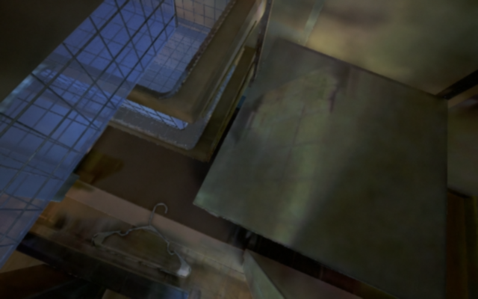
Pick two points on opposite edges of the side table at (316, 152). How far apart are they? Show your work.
Physical size ≈ 54.4 cm
Edges: (236, 117), (447, 209)
Size in the image = sqrt((447 - 236)^2 + (209 - 117)^2) = 230 px
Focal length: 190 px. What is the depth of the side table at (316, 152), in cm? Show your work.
Distance = focal length * physical size / size in the image = 190 * 54.4 / 230 = 44.9 cm
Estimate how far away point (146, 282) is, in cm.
70.0
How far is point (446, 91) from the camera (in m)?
0.58
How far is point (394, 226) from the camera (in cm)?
43.1
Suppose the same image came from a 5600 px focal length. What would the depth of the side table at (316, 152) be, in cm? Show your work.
Distance = focal length * physical size / size in the image = 5600 * 54.4 / 230 = 1324.5 cm
